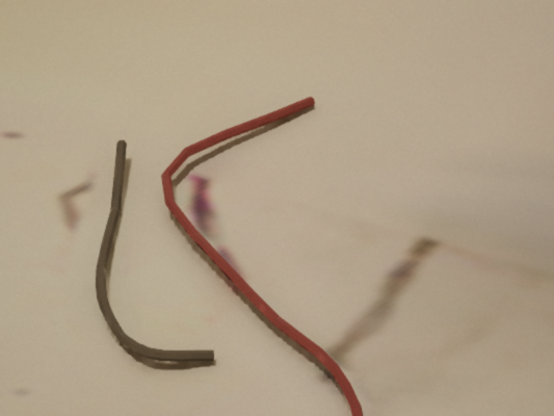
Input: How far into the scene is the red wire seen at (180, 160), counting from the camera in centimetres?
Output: 56.3 cm
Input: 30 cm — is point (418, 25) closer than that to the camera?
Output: no
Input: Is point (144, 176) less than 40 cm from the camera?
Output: no
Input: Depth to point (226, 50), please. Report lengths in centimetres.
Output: 61.5 cm
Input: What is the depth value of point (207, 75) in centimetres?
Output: 60.5 cm
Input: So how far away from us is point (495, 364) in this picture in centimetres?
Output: 49.0 cm
